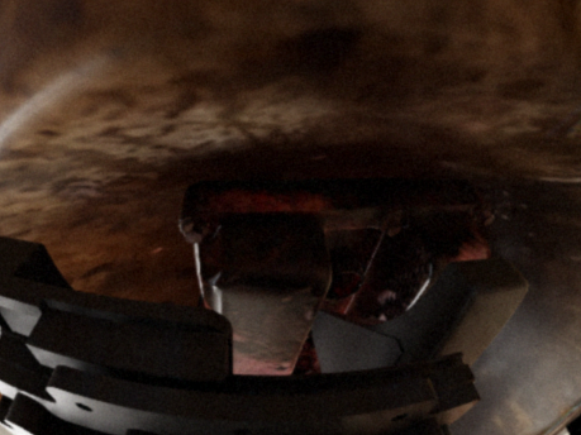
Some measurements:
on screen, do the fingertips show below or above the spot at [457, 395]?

above

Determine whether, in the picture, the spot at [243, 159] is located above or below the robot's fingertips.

above

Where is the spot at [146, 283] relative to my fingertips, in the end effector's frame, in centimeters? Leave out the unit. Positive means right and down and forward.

[-12.2, 11.1, 13.2]

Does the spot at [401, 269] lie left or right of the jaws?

right

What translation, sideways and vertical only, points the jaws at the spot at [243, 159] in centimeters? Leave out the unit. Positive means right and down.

[0.1, -6.3]

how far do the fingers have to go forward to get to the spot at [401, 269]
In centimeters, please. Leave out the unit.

0.9

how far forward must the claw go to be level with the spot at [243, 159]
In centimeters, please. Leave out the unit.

6.0

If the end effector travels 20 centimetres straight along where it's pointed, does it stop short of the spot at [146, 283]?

no

